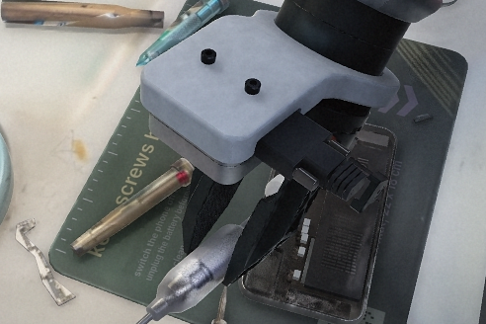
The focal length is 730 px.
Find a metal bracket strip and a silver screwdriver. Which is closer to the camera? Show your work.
Metal bracket strip: pixel (46, 277), depth: about 42.0 cm
Silver screwdriver: pixel (181, 286), depth: about 32.7 cm
Comparison: 32.7 < 42.0
Answer: silver screwdriver
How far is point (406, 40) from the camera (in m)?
0.524
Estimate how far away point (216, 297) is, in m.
0.413
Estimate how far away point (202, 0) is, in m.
0.523
